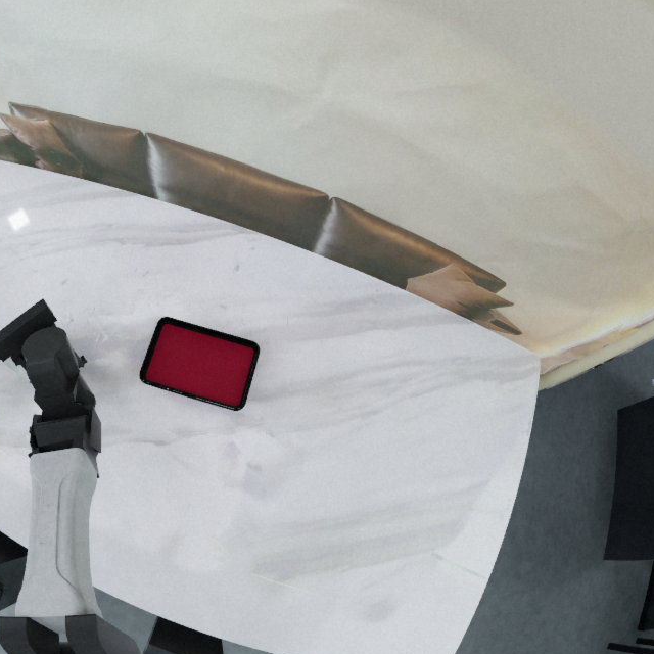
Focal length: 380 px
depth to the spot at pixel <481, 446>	76.2 cm
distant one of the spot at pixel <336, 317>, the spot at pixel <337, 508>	the spot at pixel <336, 317>
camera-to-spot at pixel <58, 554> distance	21.5 cm
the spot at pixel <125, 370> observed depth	60.7 cm
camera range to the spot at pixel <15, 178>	69.2 cm
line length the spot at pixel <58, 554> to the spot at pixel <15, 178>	94.7 cm
